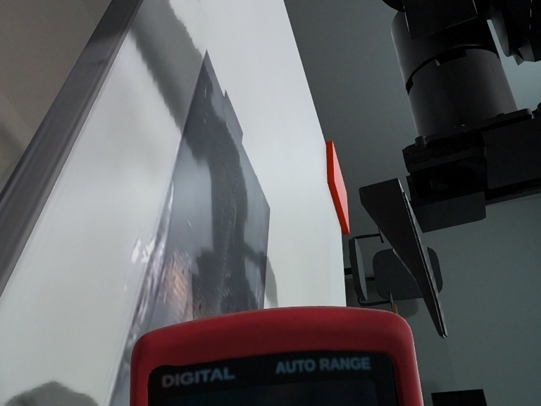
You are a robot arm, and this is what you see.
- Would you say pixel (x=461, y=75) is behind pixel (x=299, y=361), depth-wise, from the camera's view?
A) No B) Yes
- B
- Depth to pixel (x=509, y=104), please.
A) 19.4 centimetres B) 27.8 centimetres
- B
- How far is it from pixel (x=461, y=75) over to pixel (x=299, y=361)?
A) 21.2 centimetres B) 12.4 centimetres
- A
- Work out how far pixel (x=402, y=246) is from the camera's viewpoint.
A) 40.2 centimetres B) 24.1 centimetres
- B
